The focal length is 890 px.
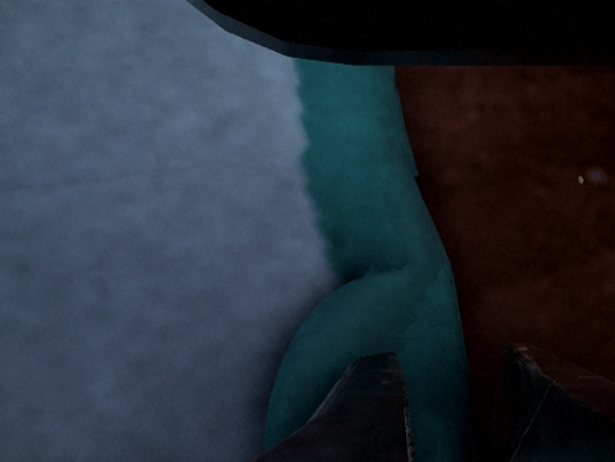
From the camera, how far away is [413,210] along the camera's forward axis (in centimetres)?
10.8

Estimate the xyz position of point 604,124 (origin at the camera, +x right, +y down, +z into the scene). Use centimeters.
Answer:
(4.5, -1.6, 13.5)

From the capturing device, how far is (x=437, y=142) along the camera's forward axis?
126 mm

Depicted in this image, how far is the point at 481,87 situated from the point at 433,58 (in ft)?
0.385

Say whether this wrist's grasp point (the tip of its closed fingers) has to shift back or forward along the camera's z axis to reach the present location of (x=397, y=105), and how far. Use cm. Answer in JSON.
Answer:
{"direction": "forward", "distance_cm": 1.7}

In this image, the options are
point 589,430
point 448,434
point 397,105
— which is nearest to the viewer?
point 589,430

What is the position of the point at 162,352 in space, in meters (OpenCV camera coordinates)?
(-0.016, 0.014, 0.100)

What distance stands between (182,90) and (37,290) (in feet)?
0.103

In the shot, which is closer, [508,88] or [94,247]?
[94,247]

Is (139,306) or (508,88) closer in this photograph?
(139,306)

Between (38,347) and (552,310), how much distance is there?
0.067 meters

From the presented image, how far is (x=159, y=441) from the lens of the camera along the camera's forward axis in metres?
0.097

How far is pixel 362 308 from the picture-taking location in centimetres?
9.3

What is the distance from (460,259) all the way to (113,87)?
0.051 m

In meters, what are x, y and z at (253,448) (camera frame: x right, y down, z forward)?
(-0.006, 0.024, 0.099)

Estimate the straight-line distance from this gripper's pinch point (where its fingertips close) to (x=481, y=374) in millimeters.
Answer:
16

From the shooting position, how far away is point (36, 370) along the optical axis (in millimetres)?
96

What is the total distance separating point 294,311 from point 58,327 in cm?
2.7

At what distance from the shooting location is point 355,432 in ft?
0.200

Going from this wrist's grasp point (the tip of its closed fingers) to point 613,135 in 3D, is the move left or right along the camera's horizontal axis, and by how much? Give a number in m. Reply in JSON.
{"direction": "right", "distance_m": 0.031}

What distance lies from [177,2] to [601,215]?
0.067 m

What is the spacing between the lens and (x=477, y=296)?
0.119m

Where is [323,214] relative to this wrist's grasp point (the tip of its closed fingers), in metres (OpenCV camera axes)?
(-0.013, -0.021, 0.009)

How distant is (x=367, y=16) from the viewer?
0.066 ft

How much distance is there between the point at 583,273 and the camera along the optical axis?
12.5 centimetres

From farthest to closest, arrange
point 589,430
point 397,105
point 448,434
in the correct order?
point 397,105
point 448,434
point 589,430

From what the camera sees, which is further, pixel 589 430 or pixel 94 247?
pixel 94 247
